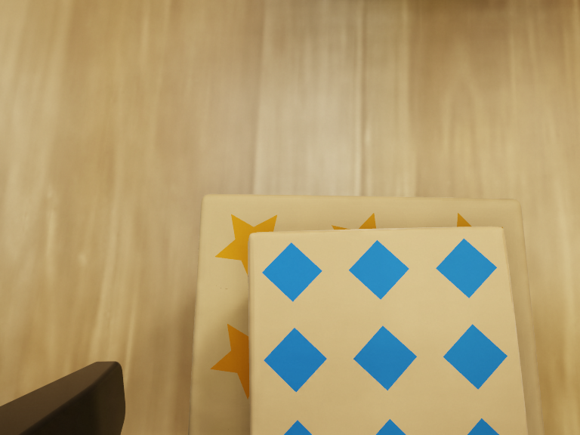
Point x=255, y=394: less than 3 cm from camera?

No.

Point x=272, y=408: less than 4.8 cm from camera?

No.

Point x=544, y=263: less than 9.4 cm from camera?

No.

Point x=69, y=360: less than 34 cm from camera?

Yes.

